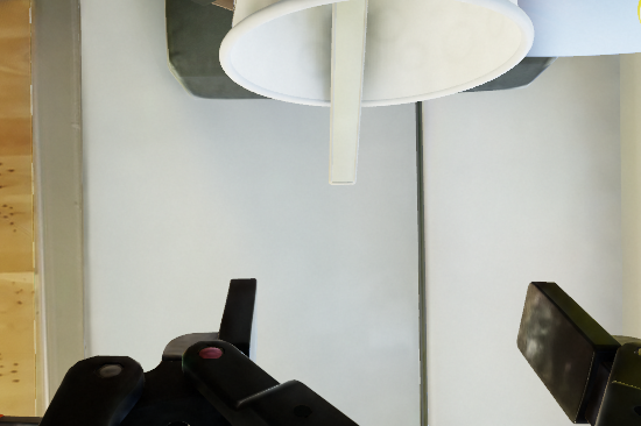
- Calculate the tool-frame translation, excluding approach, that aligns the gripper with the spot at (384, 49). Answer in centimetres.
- Go 0.8 centimetres right and 6.5 centimetres up.
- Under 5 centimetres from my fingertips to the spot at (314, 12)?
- No.
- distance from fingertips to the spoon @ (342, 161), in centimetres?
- 6.7 centimetres in a straight line.
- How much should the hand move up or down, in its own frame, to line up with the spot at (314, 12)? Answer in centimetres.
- Move 7.8 centimetres up.
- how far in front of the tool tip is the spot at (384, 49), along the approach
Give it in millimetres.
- 68 millimetres forward.
